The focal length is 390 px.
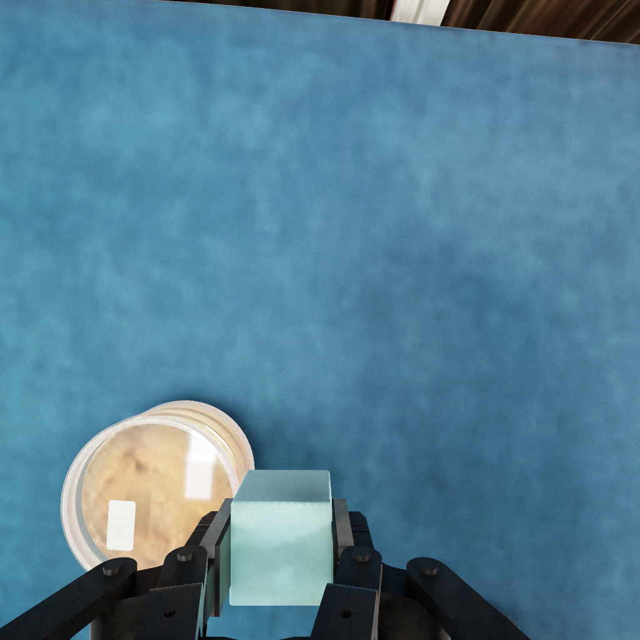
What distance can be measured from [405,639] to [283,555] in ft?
0.16

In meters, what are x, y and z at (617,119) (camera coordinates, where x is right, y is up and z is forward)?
(0.185, 0.125, 0.241)

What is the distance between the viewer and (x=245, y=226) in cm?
24.0

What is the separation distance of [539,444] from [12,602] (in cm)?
33.8

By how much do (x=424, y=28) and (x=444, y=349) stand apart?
201mm

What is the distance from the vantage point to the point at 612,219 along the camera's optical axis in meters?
0.24

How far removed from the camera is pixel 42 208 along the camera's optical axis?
24.1 cm

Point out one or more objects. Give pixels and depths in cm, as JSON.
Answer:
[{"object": "light blue block", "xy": [282, 517], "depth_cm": 13.5}]

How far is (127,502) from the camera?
0.19 m

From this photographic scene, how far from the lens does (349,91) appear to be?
0.793ft

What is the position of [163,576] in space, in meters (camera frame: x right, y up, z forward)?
(-0.042, -0.069, 0.104)

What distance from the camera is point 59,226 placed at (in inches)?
9.46

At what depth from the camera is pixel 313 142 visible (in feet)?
0.79

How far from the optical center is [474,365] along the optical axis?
0.785 ft

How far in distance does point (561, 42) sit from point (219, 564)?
33.2cm

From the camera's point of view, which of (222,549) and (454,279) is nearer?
(222,549)

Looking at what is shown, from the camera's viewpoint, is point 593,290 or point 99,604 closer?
point 99,604

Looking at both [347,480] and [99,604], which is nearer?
[99,604]
